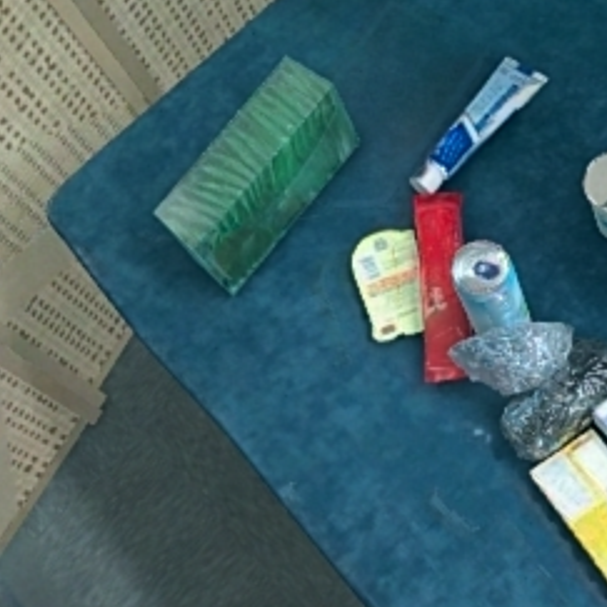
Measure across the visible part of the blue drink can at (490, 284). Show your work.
Physical size ~ 5.6 cm
Opposite edges: (460, 295), (516, 276)
Apparent size = sqrt((516 - 460)**2 + (295 - 276)**2) = 59 px
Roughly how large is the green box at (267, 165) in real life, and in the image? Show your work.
Physical size ~ 24.0 cm
Opposite edges: (192, 255), (334, 87)
Apparent size = sqrt((334 - 192)**2 + (255 - 87)**2) = 220 px
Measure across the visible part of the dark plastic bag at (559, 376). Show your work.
Physical size ~ 11.7 cm
Opposite edges: (522, 322), (591, 422)
Apparent size = sqrt((591 - 522)**2 + (422 - 322)**2) = 121 px
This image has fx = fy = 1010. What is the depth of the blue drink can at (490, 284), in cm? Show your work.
Distance from the camera = focal length * physical size / apparent size = 1010 * 5.6 / 59 = 95.9 cm
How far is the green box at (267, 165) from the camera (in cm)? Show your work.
Distance from the camera = focal length * physical size / apparent size = 1010 * 24.0 / 220 = 110.2 cm
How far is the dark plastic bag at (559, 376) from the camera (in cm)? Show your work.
Distance from the camera = focal length * physical size / apparent size = 1010 * 11.7 / 121 = 97.7 cm
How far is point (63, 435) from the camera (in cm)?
194.4
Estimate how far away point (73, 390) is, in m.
1.930
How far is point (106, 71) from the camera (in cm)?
171.0
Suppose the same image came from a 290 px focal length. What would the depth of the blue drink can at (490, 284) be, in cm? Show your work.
Distance from the camera = focal length * physical size / apparent size = 290 * 5.6 / 59 = 27.5 cm
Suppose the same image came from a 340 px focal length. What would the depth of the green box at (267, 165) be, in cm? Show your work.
Distance from the camera = focal length * physical size / apparent size = 340 * 24.0 / 220 = 37.1 cm
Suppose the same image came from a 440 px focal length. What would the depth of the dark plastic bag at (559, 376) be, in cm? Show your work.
Distance from the camera = focal length * physical size / apparent size = 440 * 11.7 / 121 = 42.5 cm
